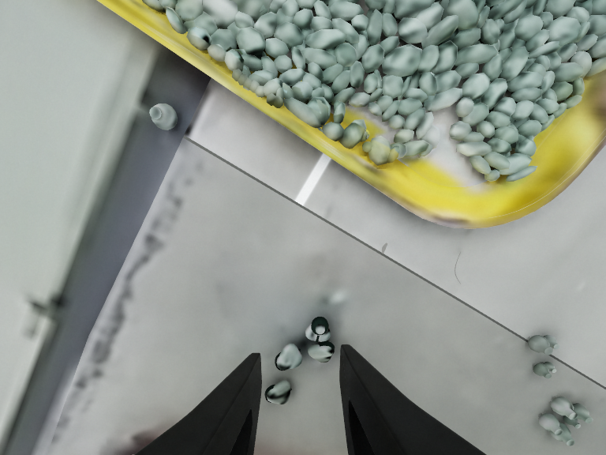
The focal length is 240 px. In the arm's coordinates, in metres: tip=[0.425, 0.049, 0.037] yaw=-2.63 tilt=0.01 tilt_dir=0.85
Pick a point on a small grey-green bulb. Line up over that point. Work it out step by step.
Small grey-green bulb: pixel (562, 406)
Spot straight below the gripper: (301, 316)
Error right in the image ≈ 0.121 m
Error up in the image ≈ -0.044 m
Image right, in the arm's axes = (cos(yaw), sin(yaw)) = (cos(-2.63), sin(-2.63)) = (-0.872, -0.490)
Image up, in the arm's axes = (-sin(yaw), cos(yaw)) = (0.490, -0.872)
Move = error right · image right + error up · image up = 0.121 · (-0.872, -0.490) + (-0.044) · (0.490, -0.872) = (-0.127, -0.021) m
Target = tip + move = (0.425, 0.049) + (-0.127, -0.021) = (0.298, 0.028) m
Distance to move = √((-0.127)² + (-0.021)²) = 0.129 m
Lined up already (within 0.02 m)? 0.129 ≥ 0.02, so no
